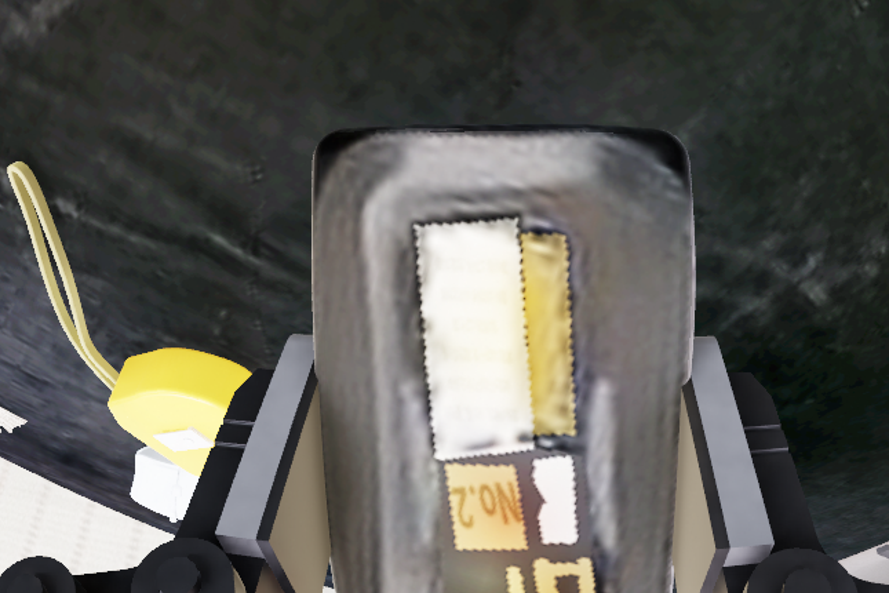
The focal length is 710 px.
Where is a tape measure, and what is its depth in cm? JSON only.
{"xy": [160, 390], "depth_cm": 26.3}
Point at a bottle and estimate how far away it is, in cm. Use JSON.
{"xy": [534, 546], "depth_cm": 8.6}
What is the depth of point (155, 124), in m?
0.207
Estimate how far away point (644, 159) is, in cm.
8.6
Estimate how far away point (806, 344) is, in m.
0.317
